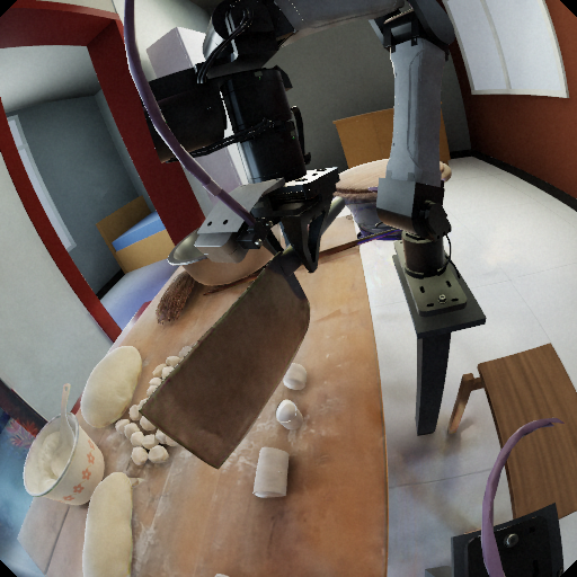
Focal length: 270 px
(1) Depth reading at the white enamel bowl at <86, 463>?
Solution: The white enamel bowl at <86, 463> sits 267 millimeters from the camera.
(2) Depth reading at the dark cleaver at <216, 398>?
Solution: The dark cleaver at <216, 398> sits 204 millimeters from the camera.
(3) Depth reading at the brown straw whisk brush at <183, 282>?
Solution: The brown straw whisk brush at <183, 282> sits 685 millimeters from the camera.
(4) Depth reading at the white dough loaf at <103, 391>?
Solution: The white dough loaf at <103, 391> sits 382 millimeters from the camera.
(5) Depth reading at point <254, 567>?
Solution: Point <254, 567> sits 166 millimeters from the camera.
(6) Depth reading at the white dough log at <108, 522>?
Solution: The white dough log at <108, 522> sits 196 millimeters from the camera.
